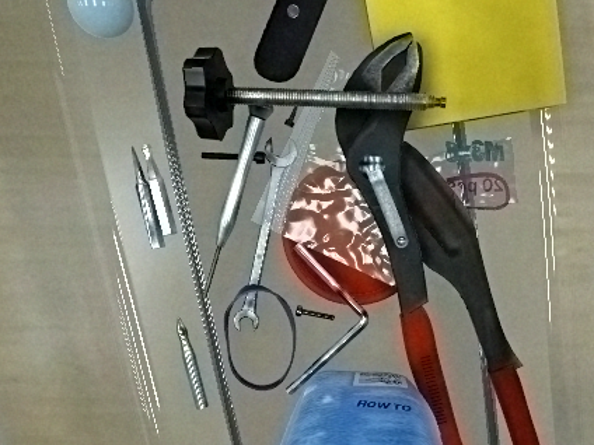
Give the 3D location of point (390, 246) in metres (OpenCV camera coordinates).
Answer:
(0.043, 0.012, 0.237)

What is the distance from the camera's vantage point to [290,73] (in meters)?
0.252

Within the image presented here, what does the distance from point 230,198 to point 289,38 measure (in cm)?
7.1

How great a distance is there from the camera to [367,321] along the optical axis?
0.246 metres

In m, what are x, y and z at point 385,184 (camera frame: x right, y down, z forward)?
(0.040, -0.014, 0.233)

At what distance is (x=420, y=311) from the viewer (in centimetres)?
23.6

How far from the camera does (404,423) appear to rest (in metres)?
0.180

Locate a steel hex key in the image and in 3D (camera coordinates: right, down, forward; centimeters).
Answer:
(348, 337), at (2.6, 5.4, 24.8)

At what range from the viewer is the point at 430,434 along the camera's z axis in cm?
17.9

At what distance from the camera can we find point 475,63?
235 millimetres

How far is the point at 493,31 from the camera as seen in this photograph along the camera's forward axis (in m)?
0.233

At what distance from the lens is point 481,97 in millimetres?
235
